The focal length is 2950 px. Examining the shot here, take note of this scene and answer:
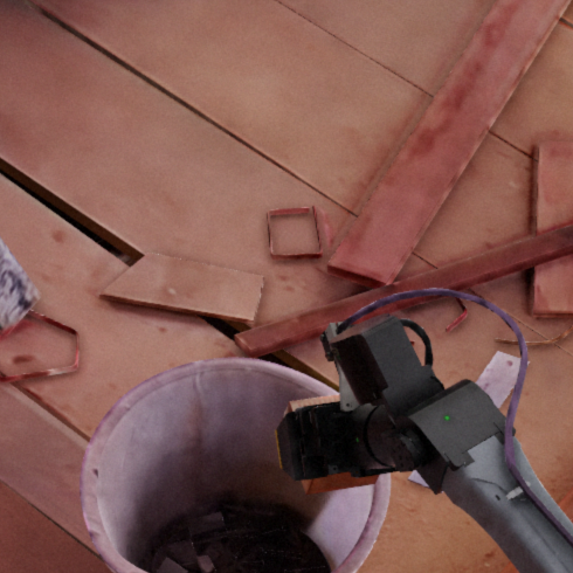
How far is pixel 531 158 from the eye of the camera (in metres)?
3.255

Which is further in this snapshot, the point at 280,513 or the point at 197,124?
the point at 197,124

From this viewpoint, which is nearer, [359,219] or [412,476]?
[412,476]

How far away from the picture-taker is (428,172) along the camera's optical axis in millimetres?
3221

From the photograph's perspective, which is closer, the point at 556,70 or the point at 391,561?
the point at 391,561

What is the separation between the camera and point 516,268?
312.1cm

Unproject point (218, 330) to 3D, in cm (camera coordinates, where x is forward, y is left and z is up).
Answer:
(309.0, 7.2, -4.6)

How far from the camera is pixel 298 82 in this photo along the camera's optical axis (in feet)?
10.975

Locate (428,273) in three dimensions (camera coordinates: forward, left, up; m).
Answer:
(3.108, -0.150, 0.014)

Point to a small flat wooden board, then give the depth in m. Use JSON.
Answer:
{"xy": [222, 294], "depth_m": 3.115}

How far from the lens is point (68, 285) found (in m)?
3.137

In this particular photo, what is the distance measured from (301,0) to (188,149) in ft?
0.902

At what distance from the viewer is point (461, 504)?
2.389m

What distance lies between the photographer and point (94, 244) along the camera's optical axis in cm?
317.7

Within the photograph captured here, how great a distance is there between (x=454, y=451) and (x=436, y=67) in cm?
106.5

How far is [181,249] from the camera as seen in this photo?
3170 millimetres

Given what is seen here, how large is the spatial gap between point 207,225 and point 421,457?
86.1 cm

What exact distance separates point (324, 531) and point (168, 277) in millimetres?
409
